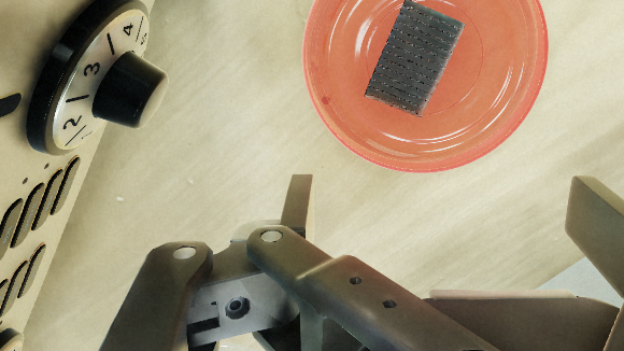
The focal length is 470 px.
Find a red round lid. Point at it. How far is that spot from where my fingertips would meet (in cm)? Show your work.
Where the fingertips would meet: pixel (435, 184), depth ~ 17.1 cm
Red round lid: pixel (455, 76), depth ~ 18.0 cm
Ahead = object depth - fingertip depth = 18.0 - 17.1 = 0.9 cm
Right of the fingertips ~ 0.9 cm
Down from the fingertips ~ -4.0 cm
Total distance = sqrt(ahead**2 + right**2 + down**2) = sqrt(0.9**2 + 0.9**2 + (-4.0)**2) = 4.2 cm
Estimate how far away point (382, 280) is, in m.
0.09
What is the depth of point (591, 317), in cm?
9.0
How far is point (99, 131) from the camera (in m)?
0.18
